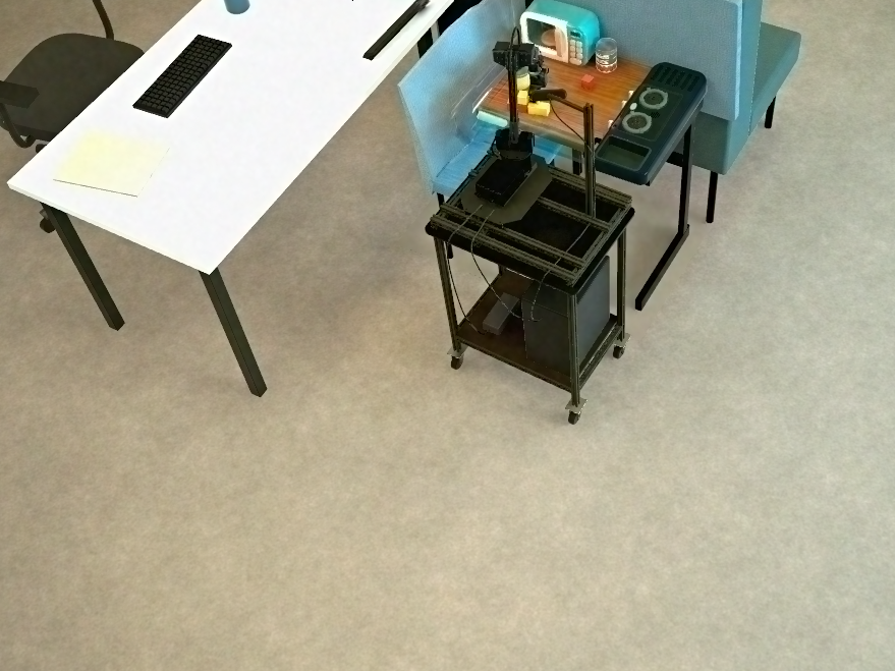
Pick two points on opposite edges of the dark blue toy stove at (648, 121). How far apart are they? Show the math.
Actual size ≈ 18.7 cm
Opposite edges: (624, 105), (676, 139)
Size in pixels = √((676 - 624)² + (139 - 105)²) = 62 px
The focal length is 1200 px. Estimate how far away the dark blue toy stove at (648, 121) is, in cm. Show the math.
Depth = focal length · actual size / size in pixels = 1200 · 18.7 / 62 = 361.9 cm
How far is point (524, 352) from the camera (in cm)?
372.4
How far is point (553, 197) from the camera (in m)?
3.434
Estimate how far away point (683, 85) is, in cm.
356.5
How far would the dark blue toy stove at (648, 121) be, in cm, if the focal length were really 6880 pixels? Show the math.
Depth = focal length · actual size / size in pixels = 6880 · 18.7 / 62 = 2075.1 cm
